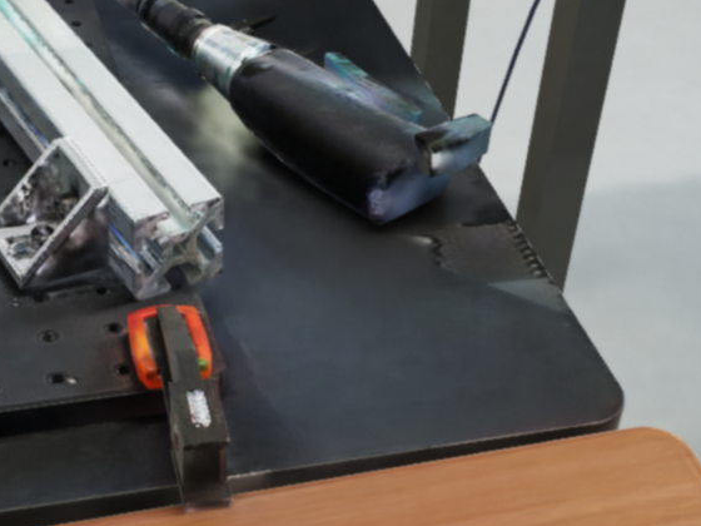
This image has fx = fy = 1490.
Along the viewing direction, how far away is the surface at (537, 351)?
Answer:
0.613 metres
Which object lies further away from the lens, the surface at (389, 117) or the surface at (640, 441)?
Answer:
the surface at (389, 117)
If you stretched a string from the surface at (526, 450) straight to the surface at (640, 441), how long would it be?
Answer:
0.044 metres
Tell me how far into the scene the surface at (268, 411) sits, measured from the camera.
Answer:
0.571 metres
